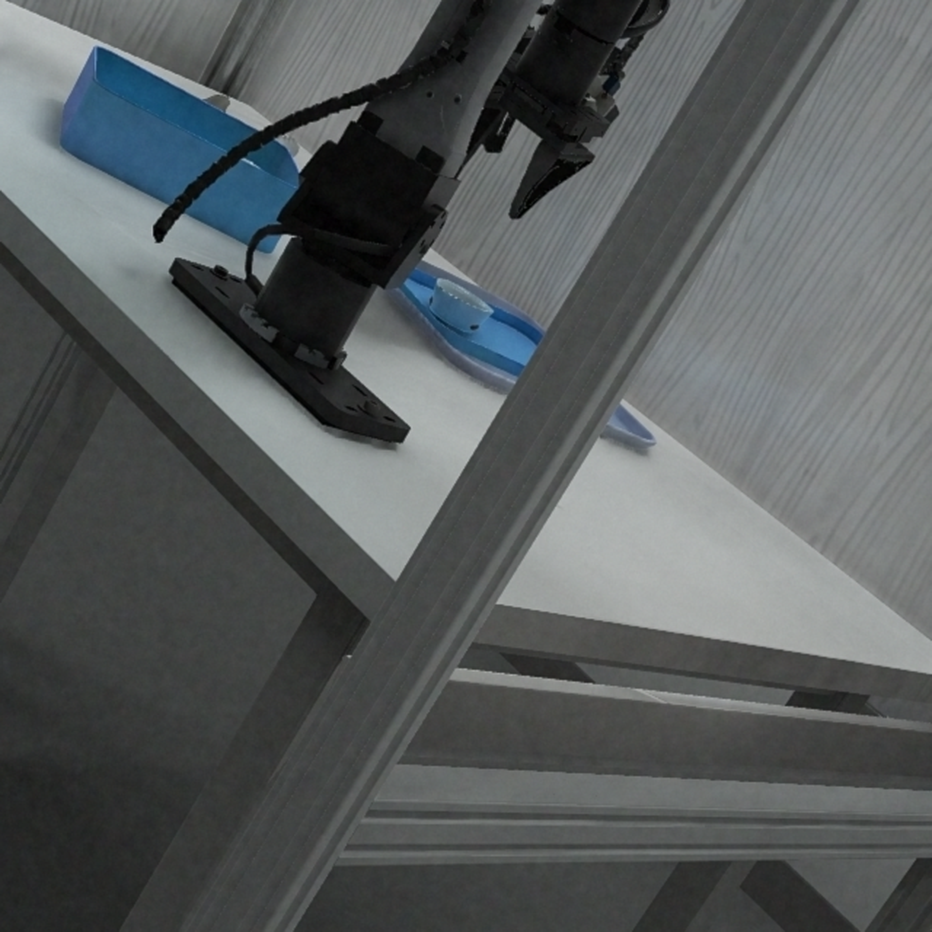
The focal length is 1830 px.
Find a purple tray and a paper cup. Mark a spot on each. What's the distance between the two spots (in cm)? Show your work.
Purple tray: at (479, 367), depth ≈ 142.5 cm
Paper cup: at (455, 312), depth ≈ 154.5 cm
Offset across the image ≈ 5.7 cm
Depth offset = 154.5 − 142.5 = 12.0 cm
Distance = √(offset across the image² + depth offset²) = √(5.7² + 12.0²) = 13.3 cm
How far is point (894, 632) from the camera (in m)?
1.43
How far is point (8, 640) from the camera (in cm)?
230.9
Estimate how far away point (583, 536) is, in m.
1.19
